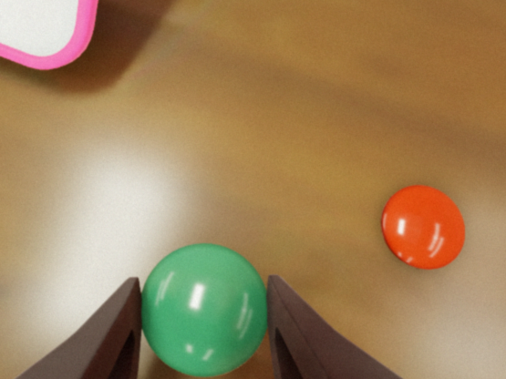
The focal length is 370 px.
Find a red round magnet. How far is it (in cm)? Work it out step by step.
Position in the image: (430, 220)
Edge pixels: (380, 227), (464, 227)
Size in pixels = 464 - 380 = 84 px
True size ≈ 3.8 cm
Distance from the camera = focal length * true size / size in pixels = 370 * 3.8 / 84 = 16.7 cm
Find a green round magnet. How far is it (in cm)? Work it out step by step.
Position in the image: (228, 312)
Edge pixels: (204, 243), (204, 377)
Size in pixels = 377 - 243 = 134 px
True size ≈ 3.9 cm
Distance from the camera = focal length * true size / size in pixels = 370 * 3.9 / 134 = 10.8 cm
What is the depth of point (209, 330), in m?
0.106
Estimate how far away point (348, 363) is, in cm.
6.5
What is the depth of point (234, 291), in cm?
10.9
